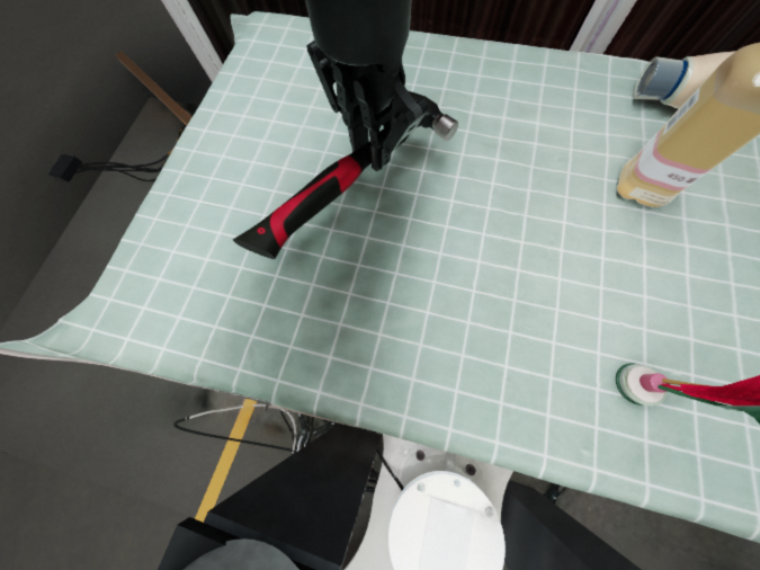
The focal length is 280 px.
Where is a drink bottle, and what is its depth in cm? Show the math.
Pixel: (725, 117)
Opposite edges: (693, 93), (736, 151)
Span in the image = √((736 − 693)² + (151 − 93)²) = 72 px
Physical span ≈ 6.9 cm
Depth = focal length × physical span ÷ span in the image = 280 × 6.9 ÷ 72 = 26.8 cm
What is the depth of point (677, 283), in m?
0.328
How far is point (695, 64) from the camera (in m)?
0.353
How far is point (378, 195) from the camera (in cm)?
37.6
